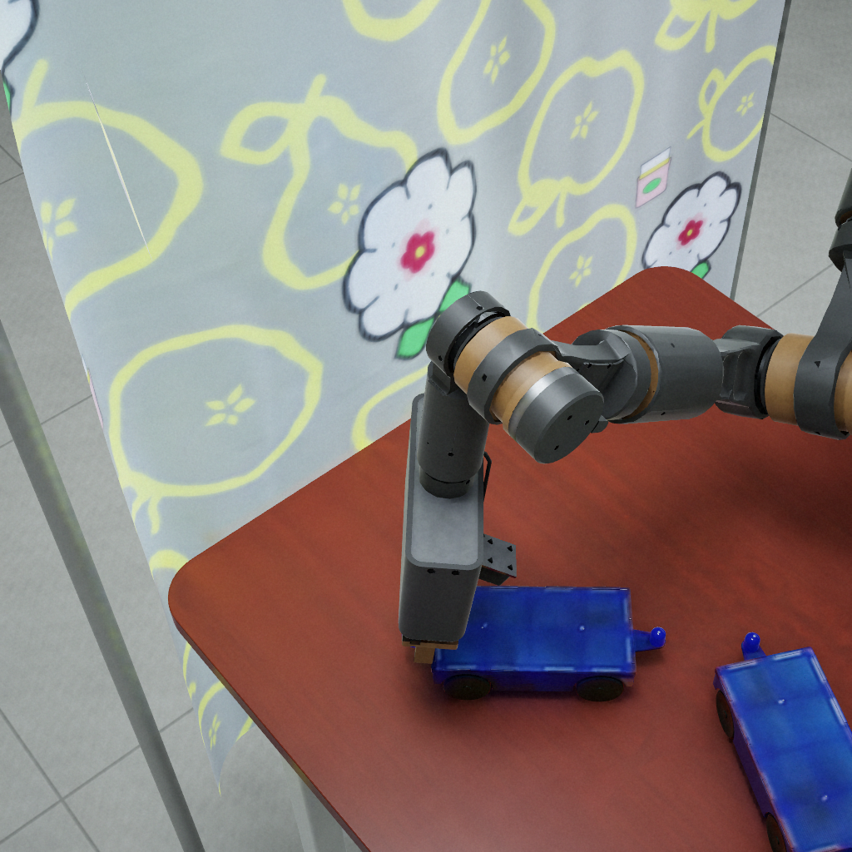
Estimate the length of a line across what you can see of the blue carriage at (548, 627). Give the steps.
Physical size ~ 8.0 cm
Endpoints: (547, 691), (549, 585)
Size in pixels = sqrt((549 - 547)**2 + (691 - 585)**2) = 106 px
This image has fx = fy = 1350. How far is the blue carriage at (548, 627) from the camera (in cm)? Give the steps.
Depth = focal length * physical size / size in pixels = 1350 * 8.0 / 106 = 101.9 cm
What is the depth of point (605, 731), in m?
1.001
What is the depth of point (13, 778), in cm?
180.0
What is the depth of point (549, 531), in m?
1.121
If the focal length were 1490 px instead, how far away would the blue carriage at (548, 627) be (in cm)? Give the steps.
Depth = focal length * physical size / size in pixels = 1490 * 8.0 / 106 = 112.5 cm
